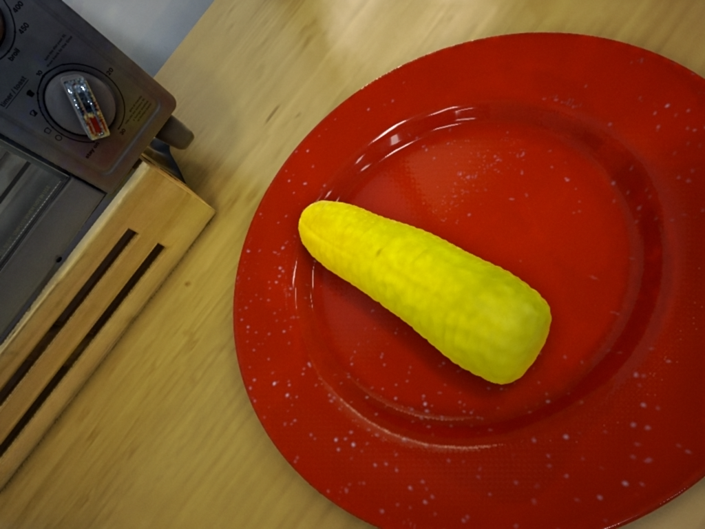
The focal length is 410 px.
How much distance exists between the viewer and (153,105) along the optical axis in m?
0.271

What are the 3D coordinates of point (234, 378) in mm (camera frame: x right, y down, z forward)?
(-74, 71, 258)

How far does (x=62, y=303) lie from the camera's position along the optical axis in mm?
283

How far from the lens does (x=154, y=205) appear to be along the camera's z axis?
294 millimetres

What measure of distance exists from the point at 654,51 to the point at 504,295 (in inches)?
6.60

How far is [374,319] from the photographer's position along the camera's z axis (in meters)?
0.227

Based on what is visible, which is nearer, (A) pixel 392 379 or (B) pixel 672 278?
(B) pixel 672 278

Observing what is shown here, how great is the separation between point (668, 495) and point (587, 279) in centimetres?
8.7

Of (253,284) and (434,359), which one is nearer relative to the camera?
(434,359)

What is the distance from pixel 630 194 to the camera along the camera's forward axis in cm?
18.8

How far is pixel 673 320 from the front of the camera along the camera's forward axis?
0.506 ft

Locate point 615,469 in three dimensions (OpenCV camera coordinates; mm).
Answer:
(90, 70, 141)

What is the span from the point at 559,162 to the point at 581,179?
0.015m

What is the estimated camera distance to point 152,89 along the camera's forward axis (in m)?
0.267

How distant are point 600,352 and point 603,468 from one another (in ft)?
0.156

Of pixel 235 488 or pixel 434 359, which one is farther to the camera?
pixel 235 488

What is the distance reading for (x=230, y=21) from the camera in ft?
1.488
